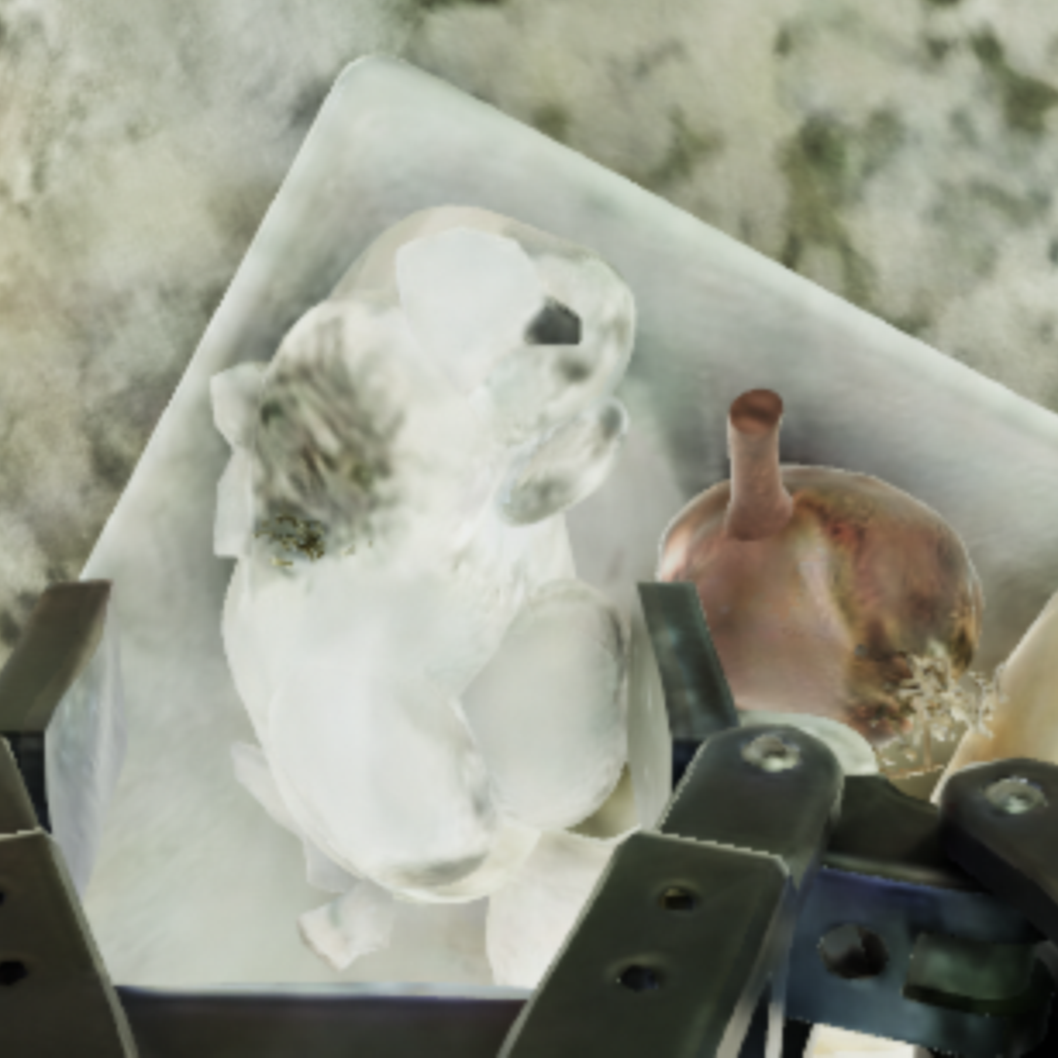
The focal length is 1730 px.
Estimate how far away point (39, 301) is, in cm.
21.0
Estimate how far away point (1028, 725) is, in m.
0.20
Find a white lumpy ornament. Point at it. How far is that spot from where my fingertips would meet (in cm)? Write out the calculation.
Where the fingertips would meet: pixel (374, 650), depth: about 19.3 cm
White lumpy ornament: pixel (349, 584), depth: about 17.6 cm
Ahead = object depth - fingertip depth = 17.6 - 19.3 = -1.7 cm
Right of the fingertips: about -0.2 cm
Down from the fingertips: about -0.9 cm
Total distance = sqrt(ahead^2 + right^2 + down^2) = sqrt((-1.7)^2 + (-0.2)^2 + (-0.9)^2) = 1.9 cm
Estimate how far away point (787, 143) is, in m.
0.22
